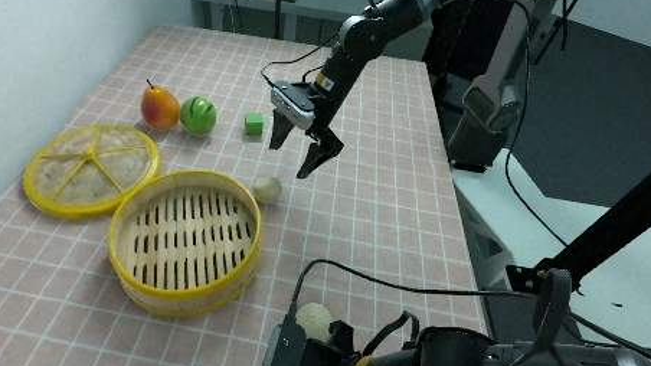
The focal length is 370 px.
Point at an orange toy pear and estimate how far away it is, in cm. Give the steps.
Location: (154, 108)
Edges: (149, 126), (167, 91)
Size in pixels = √((167 - 149)² + (126 - 91)²) = 39 px
Real size ≈ 8.0 cm
Distance from the camera = focal length × real size / size in pixels = 370 × 8.0 / 39 = 75.9 cm
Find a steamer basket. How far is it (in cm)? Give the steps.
Location: (117, 250)
Edges: (108, 243), (260, 243)
Size in pixels = 260 - 108 = 152 px
Real size ≈ 21.7 cm
Distance from the camera = focal length × real size / size in pixels = 370 × 21.7 / 152 = 52.8 cm
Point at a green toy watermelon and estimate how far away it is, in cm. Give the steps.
Location: (193, 115)
Edges: (180, 107), (214, 124)
Size in pixels = √((214 - 180)² + (124 - 107)²) = 38 px
Real size ≈ 7.3 cm
Distance from the camera = focal length × real size / size in pixels = 370 × 7.3 / 38 = 71.1 cm
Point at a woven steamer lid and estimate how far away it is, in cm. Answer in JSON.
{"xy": [62, 185], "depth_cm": 61.6}
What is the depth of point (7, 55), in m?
0.605
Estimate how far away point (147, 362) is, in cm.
47.3
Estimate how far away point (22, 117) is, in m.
0.656
